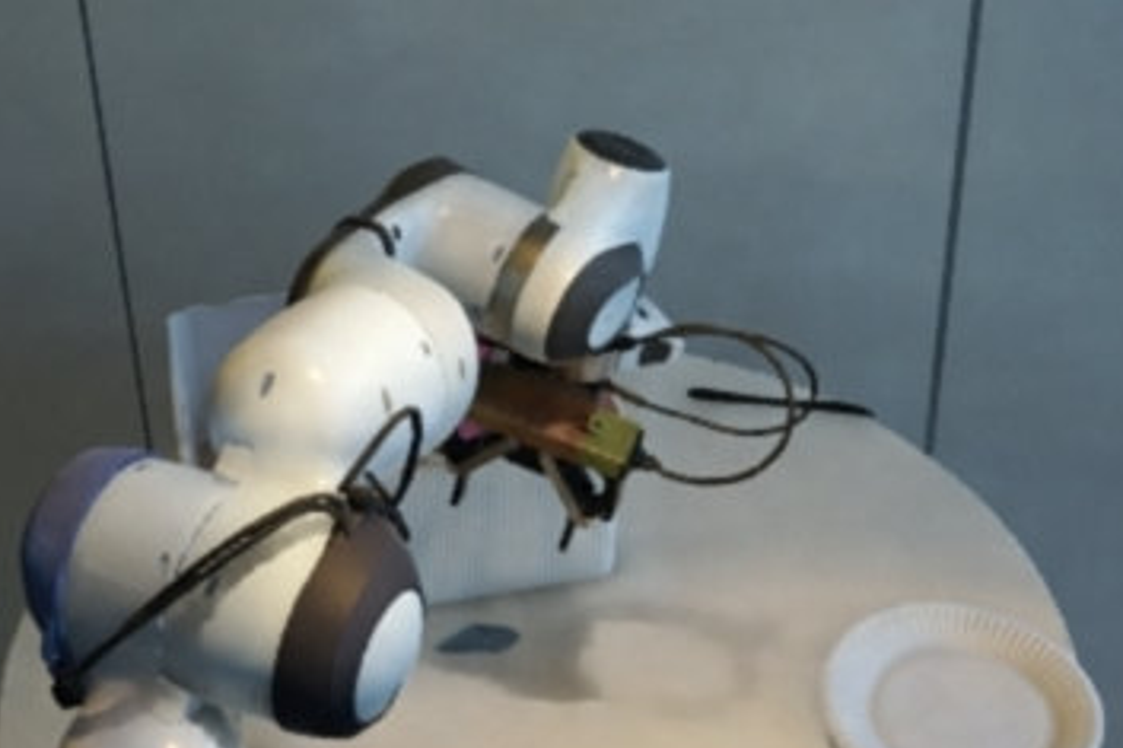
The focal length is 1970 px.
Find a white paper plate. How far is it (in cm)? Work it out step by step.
Pixel: (984, 727)
Opposite edges: (820, 705), (1099, 705)
Apparent size = 1099 - 820 = 279 px
True size: about 22.6 cm
Distance = focal length * true size / apparent size = 1970 * 22.6 / 279 = 159.6 cm
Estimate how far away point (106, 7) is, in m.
2.21
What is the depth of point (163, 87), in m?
2.26
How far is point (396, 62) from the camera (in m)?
2.20
